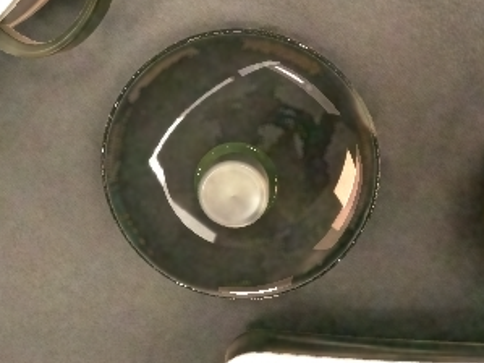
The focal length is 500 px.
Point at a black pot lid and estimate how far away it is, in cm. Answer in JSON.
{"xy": [254, 180], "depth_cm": 17.6}
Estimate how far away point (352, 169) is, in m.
0.19
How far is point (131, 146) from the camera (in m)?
0.19
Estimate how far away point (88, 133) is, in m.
0.20
